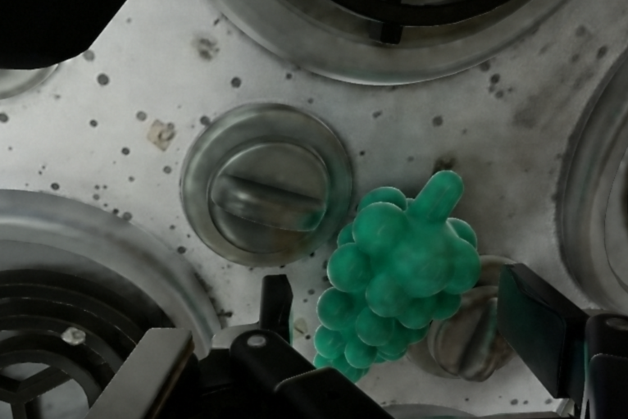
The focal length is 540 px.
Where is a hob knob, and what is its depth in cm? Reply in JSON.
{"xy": [262, 173], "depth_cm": 15.6}
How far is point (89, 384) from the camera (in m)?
0.17
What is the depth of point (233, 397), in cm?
11.1
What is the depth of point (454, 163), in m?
0.18
